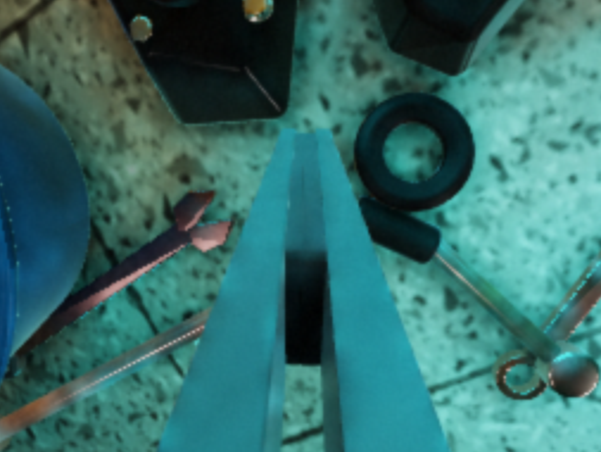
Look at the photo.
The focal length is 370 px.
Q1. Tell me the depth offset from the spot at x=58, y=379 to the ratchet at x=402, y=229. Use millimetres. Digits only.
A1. -82

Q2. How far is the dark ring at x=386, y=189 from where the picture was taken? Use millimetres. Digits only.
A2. 183

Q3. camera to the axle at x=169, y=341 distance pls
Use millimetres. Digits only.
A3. 230

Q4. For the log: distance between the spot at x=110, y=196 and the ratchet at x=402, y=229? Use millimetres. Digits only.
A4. 175

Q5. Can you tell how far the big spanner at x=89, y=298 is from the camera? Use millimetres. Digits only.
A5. 241

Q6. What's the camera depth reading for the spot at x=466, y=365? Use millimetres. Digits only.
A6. 223

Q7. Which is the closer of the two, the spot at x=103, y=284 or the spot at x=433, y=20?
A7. spot at x=433, y=20

